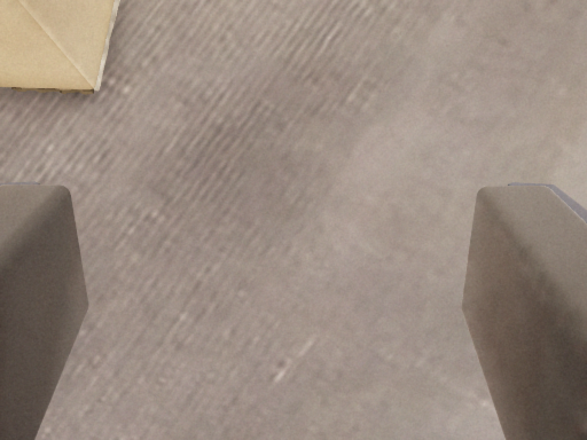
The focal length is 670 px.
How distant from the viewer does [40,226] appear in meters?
0.081

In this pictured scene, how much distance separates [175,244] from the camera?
0.180 m

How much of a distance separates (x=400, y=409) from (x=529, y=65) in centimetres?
10.3

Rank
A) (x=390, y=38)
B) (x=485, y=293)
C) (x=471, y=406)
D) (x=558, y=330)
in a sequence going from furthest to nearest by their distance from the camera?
(x=390, y=38) → (x=471, y=406) → (x=485, y=293) → (x=558, y=330)

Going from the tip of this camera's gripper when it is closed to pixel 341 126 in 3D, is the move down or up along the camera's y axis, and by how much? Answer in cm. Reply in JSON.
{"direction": "up", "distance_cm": 3.0}

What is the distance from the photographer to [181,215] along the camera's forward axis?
18.2 cm

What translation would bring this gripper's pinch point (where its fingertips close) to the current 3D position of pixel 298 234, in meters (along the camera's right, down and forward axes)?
(0.004, 0.000, 0.084)

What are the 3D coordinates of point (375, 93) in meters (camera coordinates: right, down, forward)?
(0.023, -0.036, 0.191)

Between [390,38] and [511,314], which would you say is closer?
[511,314]

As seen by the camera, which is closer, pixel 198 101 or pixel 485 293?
pixel 485 293

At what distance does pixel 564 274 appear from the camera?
0.066 meters

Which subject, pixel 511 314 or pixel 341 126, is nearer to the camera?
pixel 511 314

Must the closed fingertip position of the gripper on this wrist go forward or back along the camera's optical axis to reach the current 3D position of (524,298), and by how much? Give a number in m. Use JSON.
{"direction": "back", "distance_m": 0.025}

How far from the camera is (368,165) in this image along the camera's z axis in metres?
0.186

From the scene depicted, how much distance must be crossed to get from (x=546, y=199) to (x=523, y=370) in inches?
0.95

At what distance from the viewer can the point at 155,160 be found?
185mm

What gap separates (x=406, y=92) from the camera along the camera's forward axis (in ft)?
0.626

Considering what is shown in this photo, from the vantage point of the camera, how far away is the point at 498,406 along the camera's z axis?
8.2cm

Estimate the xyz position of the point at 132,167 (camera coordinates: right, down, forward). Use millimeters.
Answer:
(-44, -14, 185)

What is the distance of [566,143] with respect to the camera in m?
0.189

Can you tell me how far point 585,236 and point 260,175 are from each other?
0.388 feet

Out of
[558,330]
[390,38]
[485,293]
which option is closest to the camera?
[558,330]

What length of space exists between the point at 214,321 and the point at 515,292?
0.112 meters

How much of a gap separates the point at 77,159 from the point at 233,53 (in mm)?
53

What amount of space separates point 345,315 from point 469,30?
0.090 meters

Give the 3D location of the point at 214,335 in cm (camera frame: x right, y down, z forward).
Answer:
(-2.1, 3.0, 17.6)

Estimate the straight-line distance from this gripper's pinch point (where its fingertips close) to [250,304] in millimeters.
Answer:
83
